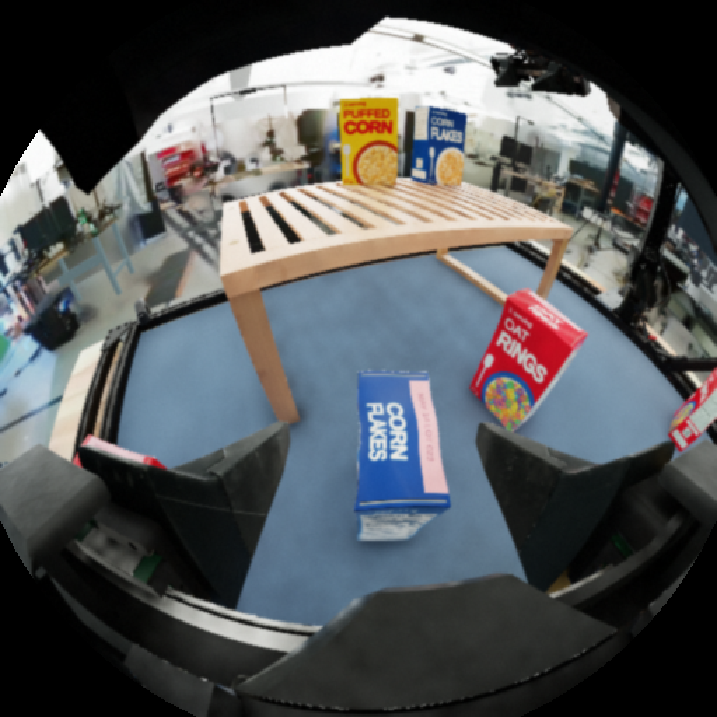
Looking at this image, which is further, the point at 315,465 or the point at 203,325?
the point at 203,325

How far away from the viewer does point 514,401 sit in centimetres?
22.9

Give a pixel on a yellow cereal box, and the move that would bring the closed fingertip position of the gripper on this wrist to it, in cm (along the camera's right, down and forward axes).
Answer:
(370, 133), offset (0.4, -32.2, 15.6)

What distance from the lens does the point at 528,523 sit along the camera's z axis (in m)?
0.064

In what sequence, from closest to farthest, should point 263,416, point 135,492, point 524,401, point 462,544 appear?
point 135,492, point 462,544, point 524,401, point 263,416

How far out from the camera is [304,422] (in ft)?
0.864

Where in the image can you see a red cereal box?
[535, 336]

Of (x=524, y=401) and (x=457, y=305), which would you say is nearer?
(x=524, y=401)

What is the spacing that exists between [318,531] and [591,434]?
318 millimetres

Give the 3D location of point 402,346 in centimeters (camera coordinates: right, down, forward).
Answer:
(5.5, -1.5, 33.7)

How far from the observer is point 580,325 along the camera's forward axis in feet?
1.224

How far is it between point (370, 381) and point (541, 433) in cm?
22.9

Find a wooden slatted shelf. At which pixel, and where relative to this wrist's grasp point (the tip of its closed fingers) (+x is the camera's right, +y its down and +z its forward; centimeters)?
(458, 210), offset (8.8, -17.9, 11.9)

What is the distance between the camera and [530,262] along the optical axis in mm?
541

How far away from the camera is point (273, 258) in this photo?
0.147 meters

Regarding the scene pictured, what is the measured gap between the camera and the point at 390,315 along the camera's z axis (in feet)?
1.253

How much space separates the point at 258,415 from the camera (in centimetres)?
26.8

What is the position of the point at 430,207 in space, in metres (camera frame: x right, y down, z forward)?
(0.070, -0.146, 0.228)

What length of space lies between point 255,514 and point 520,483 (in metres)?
0.087

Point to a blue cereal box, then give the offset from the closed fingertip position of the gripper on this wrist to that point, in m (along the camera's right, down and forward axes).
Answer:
[385, 411], offset (0.002, -0.008, 0.018)

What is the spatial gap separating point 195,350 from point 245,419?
156 mm
